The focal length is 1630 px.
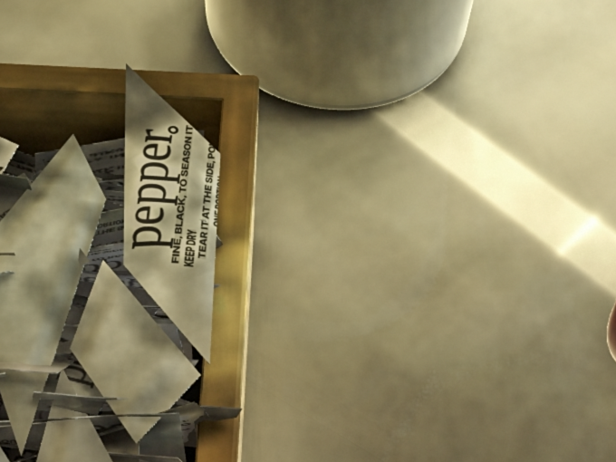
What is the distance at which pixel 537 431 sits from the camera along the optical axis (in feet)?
1.307

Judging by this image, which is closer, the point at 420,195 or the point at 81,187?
the point at 81,187

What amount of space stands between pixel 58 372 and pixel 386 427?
0.110 m

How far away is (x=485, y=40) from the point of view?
0.472m

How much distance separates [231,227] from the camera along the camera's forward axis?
0.352 meters

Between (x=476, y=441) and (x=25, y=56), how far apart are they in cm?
16.9

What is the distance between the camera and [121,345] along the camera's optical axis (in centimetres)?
31.9

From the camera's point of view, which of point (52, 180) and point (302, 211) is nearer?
point (52, 180)

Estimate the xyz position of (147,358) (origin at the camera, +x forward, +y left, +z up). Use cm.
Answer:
(31.7, 3.1, -2.5)

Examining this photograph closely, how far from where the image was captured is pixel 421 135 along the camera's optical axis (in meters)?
0.450

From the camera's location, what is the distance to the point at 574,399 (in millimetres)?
404

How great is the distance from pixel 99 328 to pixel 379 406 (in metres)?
0.101

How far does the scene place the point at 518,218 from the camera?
17.14 inches

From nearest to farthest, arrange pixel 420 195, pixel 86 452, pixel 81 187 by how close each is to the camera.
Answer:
pixel 86 452
pixel 81 187
pixel 420 195

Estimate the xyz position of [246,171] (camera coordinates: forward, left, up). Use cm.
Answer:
(36.1, 1.4, 1.3)

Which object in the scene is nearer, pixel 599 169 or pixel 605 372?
pixel 605 372

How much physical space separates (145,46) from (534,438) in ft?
0.522

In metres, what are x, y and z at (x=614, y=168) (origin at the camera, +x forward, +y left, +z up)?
(0.447, -0.084, 0.017)

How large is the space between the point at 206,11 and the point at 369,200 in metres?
0.075

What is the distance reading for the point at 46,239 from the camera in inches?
13.09

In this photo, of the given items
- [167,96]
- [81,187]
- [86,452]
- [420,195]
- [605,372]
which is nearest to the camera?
[86,452]

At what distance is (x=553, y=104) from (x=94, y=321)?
18.4 centimetres

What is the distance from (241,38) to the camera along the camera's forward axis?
443 millimetres
